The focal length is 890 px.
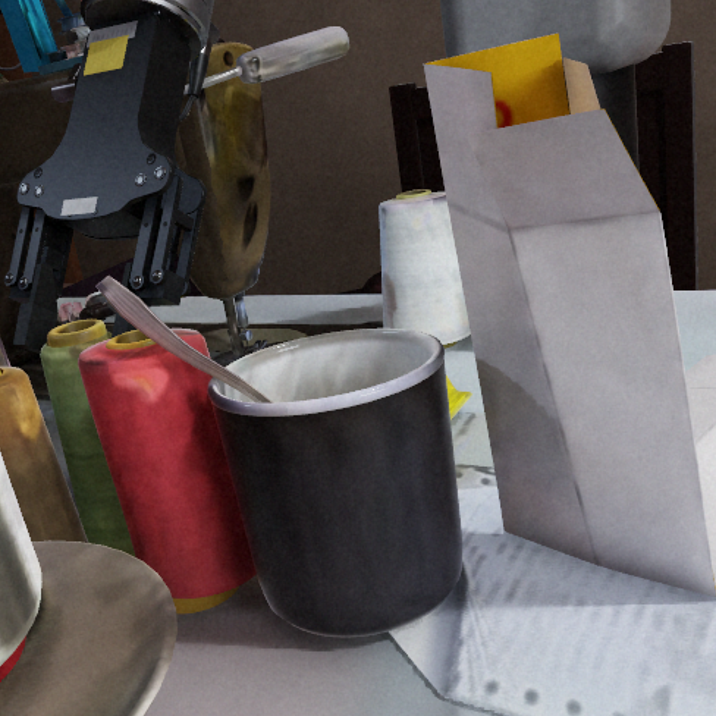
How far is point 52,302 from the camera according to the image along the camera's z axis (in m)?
0.396

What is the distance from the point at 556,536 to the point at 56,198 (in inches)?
10.09

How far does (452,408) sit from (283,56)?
26.3 cm

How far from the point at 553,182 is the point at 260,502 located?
0.140 meters

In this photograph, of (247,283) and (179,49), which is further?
(247,283)

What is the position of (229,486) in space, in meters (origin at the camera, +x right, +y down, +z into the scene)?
(-0.049, 0.049, 0.336)

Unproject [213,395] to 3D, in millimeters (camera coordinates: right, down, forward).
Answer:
(-49, 13, 299)

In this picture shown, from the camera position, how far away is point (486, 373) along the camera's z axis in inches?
13.12

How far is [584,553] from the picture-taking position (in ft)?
1.104

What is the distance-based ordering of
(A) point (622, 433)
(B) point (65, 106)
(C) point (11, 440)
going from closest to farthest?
(A) point (622, 433), (C) point (11, 440), (B) point (65, 106)

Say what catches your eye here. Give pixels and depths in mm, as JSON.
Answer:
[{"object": "spoon", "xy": [109, 286], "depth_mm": 301}, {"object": "dark cup", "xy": [371, 429], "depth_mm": 282}, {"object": "white machine lamp", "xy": [276, 55], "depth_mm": 572}]

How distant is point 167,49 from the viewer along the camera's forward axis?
39.7 centimetres

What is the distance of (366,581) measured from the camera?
300 mm

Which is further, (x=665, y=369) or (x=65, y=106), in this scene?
(x=65, y=106)

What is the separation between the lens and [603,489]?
1.017ft

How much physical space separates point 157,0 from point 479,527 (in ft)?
0.872

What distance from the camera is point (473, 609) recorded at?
319mm

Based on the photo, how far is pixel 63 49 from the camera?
62.1cm
